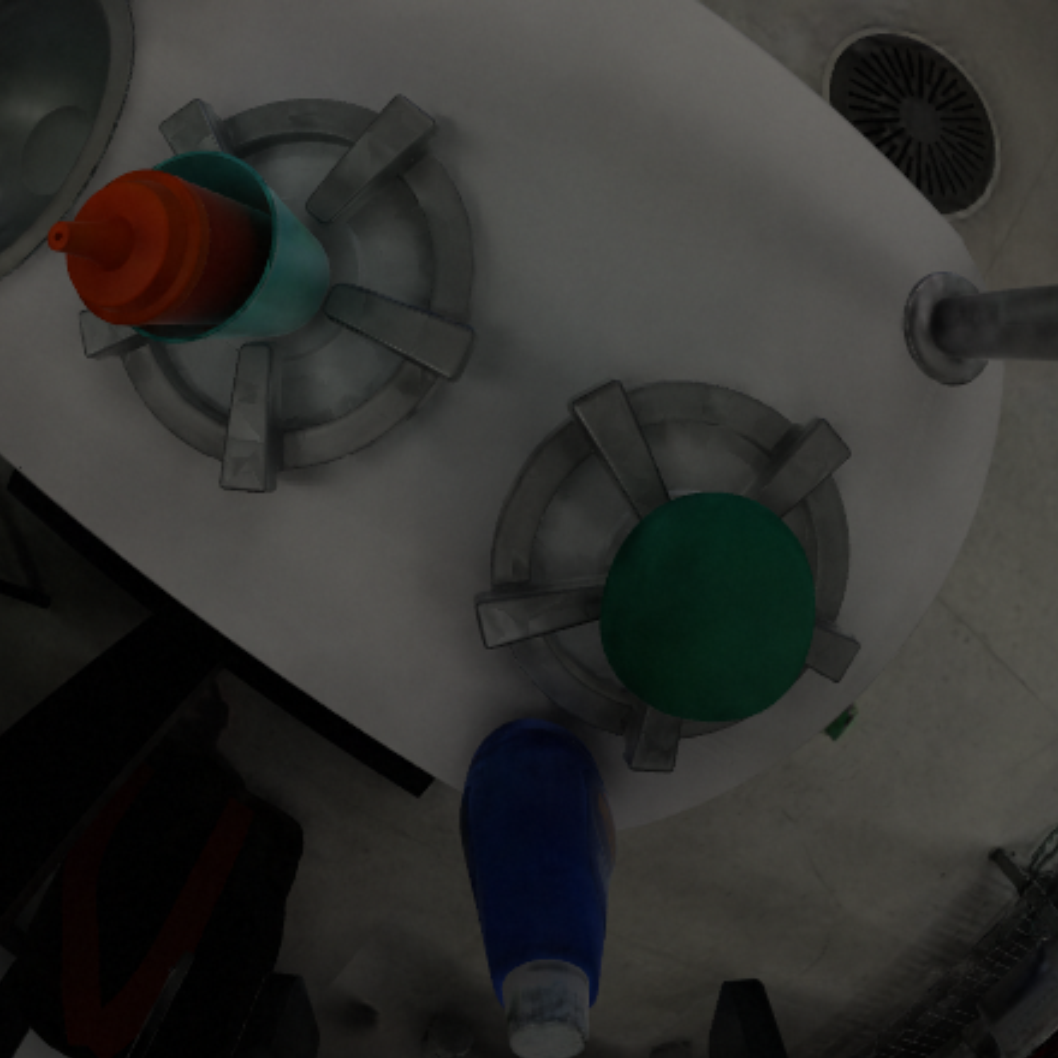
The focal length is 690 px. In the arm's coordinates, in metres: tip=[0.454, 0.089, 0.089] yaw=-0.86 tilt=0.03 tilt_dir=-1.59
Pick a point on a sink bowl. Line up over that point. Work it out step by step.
Sink bowl: at (20, 126)
Where the gripper would land: (514, 674)
Gap right in the picture: about -0.254 m
Gap up in the picture: about 0.265 m
Picture right, in the arm's axes = (cos(yaw), sin(yaw)) = (cos(-0.86), sin(-0.86)) = (0.652, -0.758)
Picture up, in the arm's axes = (-sin(yaw), cos(yaw)) = (0.758, 0.652)
Move = gap right * picture right + gap up * picture up = -0.254 * (0.652, -0.758) + 0.265 * (0.758, 0.652) = (0.035, 0.365) m
Goal = tip + move = (0.454, 0.089) + (0.035, 0.365) = (0.489, 0.454) m
Length of the move = sqrt(0.035^2 + 0.365^2) = 0.367 m
Lined up before moving (within 0.02 m)? 0.367 >= 0.02, so no
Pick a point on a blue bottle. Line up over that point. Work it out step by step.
Blue bottle: at (561, 816)
Where the gripper would land: (514, 674)
Gap right in the picture: about 0.014 m
Gap up in the picture: about -0.020 m
Picture right, in the arm's axes = (cos(yaw), sin(yaw)) = (cos(-0.86), sin(-0.86)) = (0.652, -0.758)
Picture up, in the arm's axes = (-sin(yaw), cos(yaw)) = (0.758, 0.652)
Move = gap right * picture right + gap up * picture up = 0.014 * (0.652, -0.758) + (-0.020) * (0.758, 0.652) = (-0.006, -0.024) m
Goal = tip + move = (0.454, 0.089) + (-0.006, -0.024) = (0.448, 0.065) m
Length of the move = sqrt((-0.006)^2 + (-0.024)^2) = 0.025 m
Lined up before moving (within 0.02 m)? 0.025 >= 0.02, so no
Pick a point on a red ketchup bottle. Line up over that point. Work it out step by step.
Red ketchup bottle: at (116, 270)
Where the gripper would land: (514, 674)
Gap right in the picture: about -0.079 m
Gap up in the picture: about 0.133 m
Picture right, in the arm's axes = (cos(yaw), sin(yaw)) = (cos(-0.86), sin(-0.86)) = (0.652, -0.758)
Picture up, in the arm's axes = (-sin(yaw), cos(yaw)) = (0.758, 0.652)
Move = gap right * picture right + gap up * picture up = -0.079 * (0.652, -0.758) + 0.133 * (0.758, 0.652) = (0.049, 0.147) m
Goal = tip + move = (0.454, 0.089) + (0.049, 0.147) = (0.503, 0.236) m
Length of the move = sqrt(0.049^2 + 0.147^2) = 0.155 m
Lined up before moving (within 0.02 m)? 0.155 >= 0.02, so no
